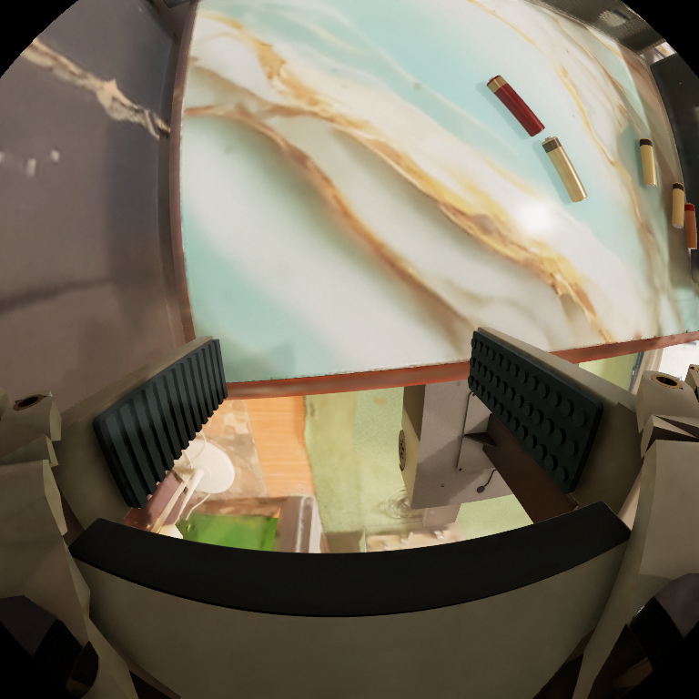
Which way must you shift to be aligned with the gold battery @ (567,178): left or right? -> Right.
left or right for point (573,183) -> Right.
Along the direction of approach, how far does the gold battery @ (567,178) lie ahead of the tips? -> Around 73 millimetres.
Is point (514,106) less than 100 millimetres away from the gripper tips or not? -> No.
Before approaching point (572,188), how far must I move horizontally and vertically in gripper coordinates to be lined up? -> 157 millimetres to the right, then 95 millimetres up.
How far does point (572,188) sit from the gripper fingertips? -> Around 197 millimetres.
